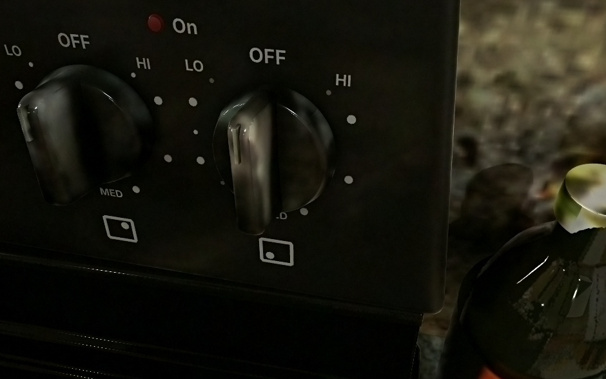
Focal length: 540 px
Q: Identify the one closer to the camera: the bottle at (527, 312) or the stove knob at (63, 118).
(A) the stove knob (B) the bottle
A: A
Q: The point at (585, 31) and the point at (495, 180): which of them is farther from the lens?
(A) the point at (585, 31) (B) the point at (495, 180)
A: B
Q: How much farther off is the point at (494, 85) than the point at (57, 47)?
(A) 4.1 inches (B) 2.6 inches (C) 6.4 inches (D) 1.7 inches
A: B
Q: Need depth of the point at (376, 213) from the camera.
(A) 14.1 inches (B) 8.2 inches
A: B
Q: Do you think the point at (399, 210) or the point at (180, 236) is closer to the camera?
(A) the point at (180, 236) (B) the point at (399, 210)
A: B
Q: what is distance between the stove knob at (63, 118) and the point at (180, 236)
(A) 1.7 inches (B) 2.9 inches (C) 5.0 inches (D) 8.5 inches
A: B
